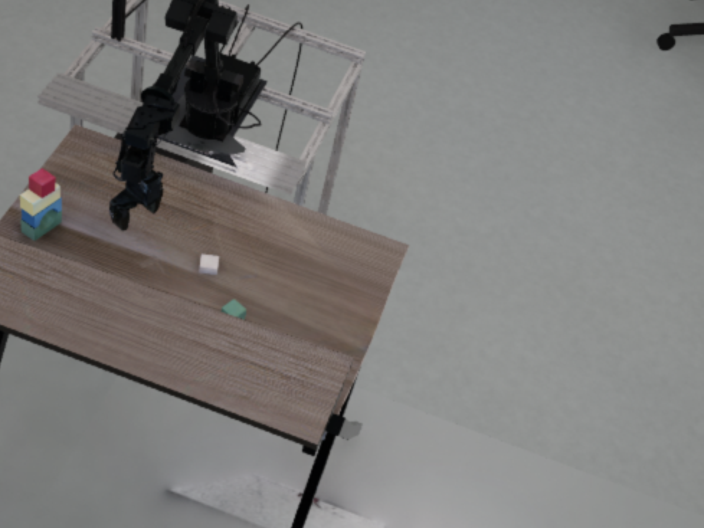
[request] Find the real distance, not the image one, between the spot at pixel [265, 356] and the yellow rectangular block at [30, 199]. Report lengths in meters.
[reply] ~0.48 metres
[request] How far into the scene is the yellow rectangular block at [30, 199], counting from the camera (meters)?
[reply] ~1.89 metres
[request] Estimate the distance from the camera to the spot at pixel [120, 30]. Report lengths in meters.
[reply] ~2.31 metres
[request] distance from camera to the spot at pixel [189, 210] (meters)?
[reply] ~2.06 metres
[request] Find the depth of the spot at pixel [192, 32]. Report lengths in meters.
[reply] ~1.85 metres
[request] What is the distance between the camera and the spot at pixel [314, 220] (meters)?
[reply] ~2.10 metres
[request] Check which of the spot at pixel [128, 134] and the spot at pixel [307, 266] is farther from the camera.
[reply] the spot at pixel [307, 266]
